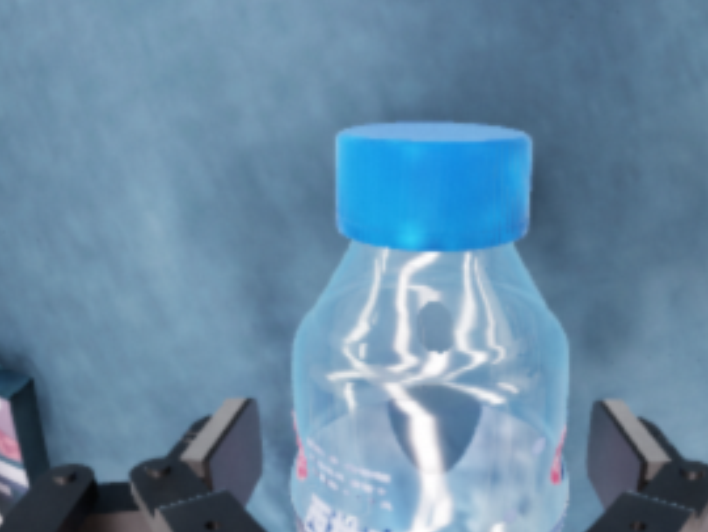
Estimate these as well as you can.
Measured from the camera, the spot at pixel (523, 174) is 4.4 inches away.
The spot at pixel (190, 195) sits 6.6 inches from the camera.
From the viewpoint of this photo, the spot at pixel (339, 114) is 6.0 inches away.
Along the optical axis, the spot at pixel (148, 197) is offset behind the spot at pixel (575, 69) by 1.3 inches.
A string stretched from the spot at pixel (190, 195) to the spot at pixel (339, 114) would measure 1.9 inches.
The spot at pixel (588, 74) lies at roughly 5.4 inches from the camera.
